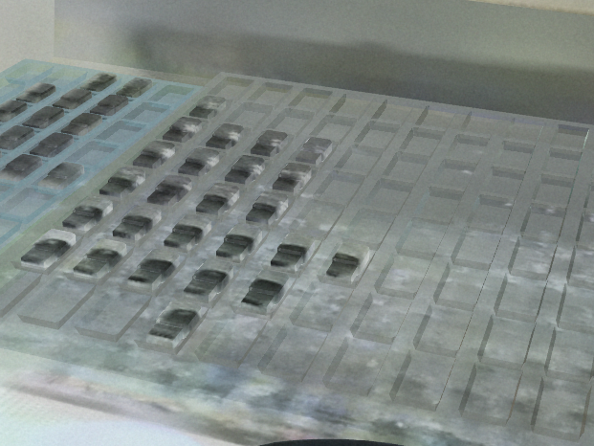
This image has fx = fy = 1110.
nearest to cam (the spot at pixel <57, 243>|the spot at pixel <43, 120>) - The spot at pixel <57, 243>
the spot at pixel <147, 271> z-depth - 50.5 centimetres
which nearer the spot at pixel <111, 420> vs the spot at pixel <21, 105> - The spot at pixel <111, 420>
